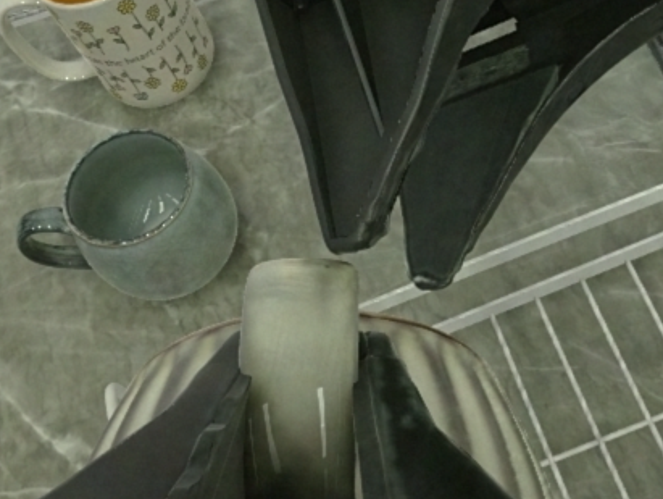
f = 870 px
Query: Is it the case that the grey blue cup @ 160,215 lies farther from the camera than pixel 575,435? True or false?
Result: true
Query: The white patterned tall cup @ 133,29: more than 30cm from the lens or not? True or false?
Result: true
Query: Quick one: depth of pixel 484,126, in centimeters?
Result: 27.5
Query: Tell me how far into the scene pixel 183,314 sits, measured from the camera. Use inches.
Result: 22.6
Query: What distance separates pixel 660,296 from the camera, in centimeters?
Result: 50.4
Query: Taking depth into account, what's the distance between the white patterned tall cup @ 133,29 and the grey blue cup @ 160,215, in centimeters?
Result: 12.5
